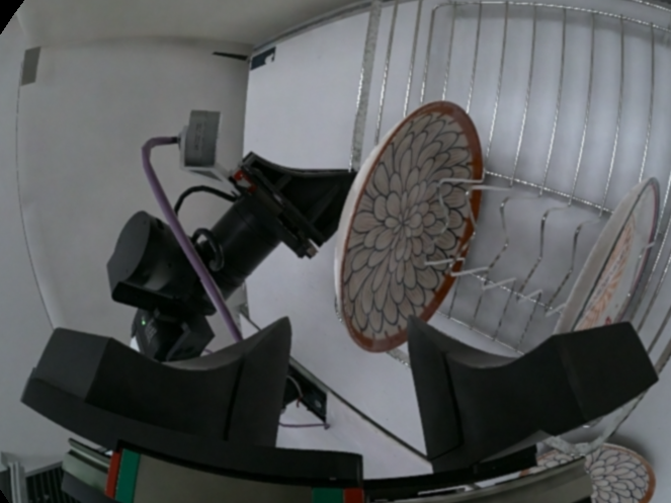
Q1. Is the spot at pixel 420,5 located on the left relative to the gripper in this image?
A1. no

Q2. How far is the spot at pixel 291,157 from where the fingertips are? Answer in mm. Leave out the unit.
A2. 444

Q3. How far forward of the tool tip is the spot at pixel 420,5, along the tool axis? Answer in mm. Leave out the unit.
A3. 271

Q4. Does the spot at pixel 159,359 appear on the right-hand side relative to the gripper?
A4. no

